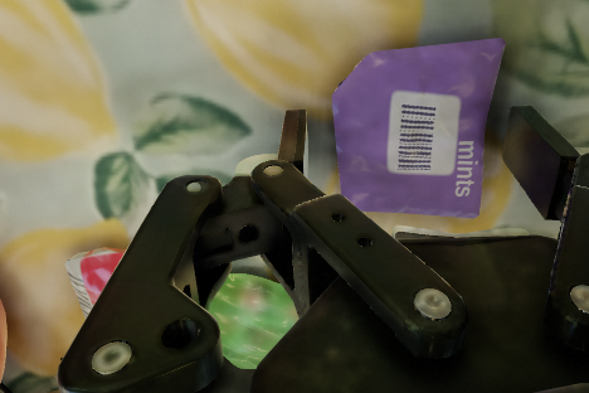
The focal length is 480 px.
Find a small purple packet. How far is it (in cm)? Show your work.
Location: (381, 142)
Edge pixels: (333, 118), (485, 128)
Apparent size = sqrt((485 - 333)^2 + (128 - 118)^2) = 152 px
Physical size: about 5.1 cm
Distance from the camera = focal length * physical size / apparent size = 480 * 5.1 / 152 = 16.1 cm
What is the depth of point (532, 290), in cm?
8.8
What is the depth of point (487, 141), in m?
0.173
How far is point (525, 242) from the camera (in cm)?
10.0
